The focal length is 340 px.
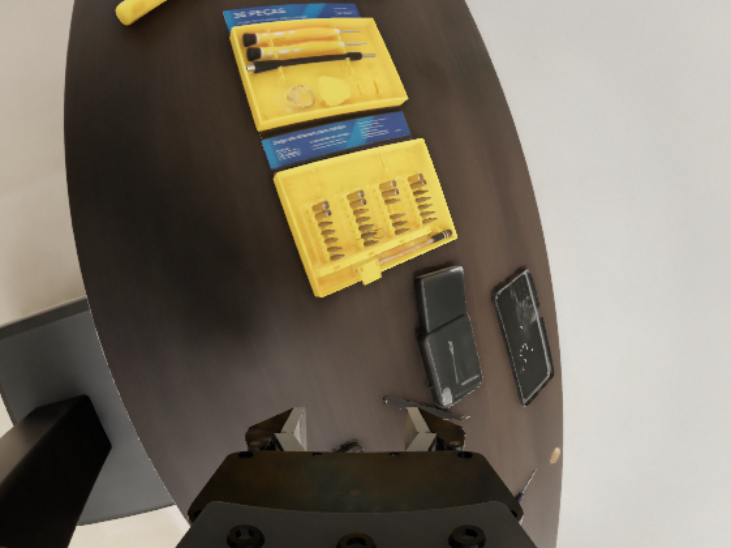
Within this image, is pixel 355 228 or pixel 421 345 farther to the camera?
pixel 421 345

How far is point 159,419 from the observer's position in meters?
0.213

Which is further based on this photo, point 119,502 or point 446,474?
point 119,502

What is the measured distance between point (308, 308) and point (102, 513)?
0.902m

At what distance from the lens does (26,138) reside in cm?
61.9

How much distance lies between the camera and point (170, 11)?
8.32 inches

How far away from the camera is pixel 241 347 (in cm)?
24.6

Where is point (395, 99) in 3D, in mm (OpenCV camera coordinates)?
(29, -163, 292)

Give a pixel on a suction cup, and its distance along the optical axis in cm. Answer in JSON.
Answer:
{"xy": [288, 98], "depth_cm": 25.3}

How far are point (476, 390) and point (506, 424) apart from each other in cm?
8.4

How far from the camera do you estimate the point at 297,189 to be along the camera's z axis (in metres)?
0.264

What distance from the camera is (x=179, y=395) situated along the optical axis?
0.222 m

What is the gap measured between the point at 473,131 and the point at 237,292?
0.305 metres

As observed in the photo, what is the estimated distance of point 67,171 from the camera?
0.183 m

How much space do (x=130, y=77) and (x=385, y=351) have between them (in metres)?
0.327

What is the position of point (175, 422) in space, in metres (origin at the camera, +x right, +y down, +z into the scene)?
(-0.146, 0.115, 0.219)

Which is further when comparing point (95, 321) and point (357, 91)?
point (357, 91)

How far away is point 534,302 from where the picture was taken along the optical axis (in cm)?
39.3

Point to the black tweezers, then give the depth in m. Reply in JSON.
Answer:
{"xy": [444, 415], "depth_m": 0.322}
